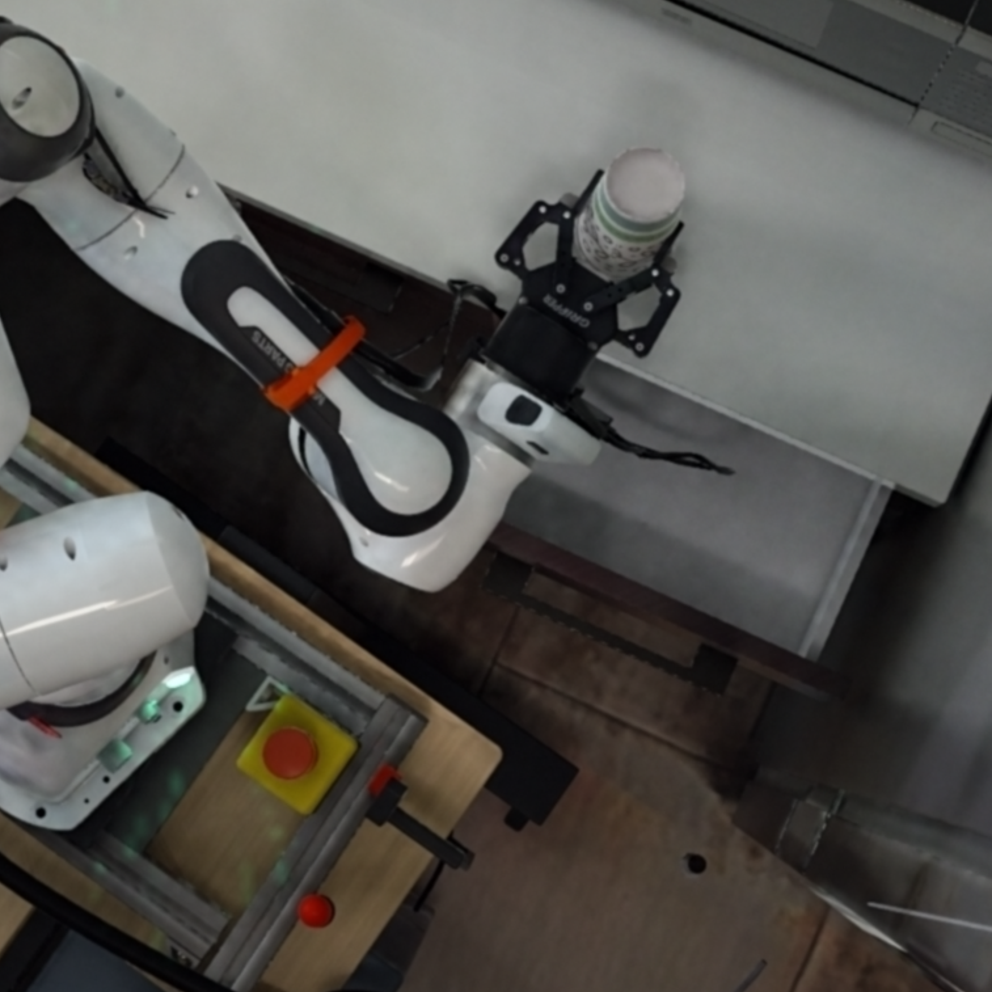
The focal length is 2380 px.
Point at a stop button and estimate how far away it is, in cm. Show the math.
Pixel: (307, 775)
Edge pixels: (260, 727), (337, 782)
Size in the image = √((337 - 260)² + (782 - 727)²) = 95 px
True size ≈ 7.6 cm
Distance from the camera = focal length × true size / size in the image = 2380 × 7.6 / 95 = 190.4 cm
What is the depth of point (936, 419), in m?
1.876
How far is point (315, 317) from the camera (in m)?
1.673
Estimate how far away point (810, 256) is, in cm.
189.5
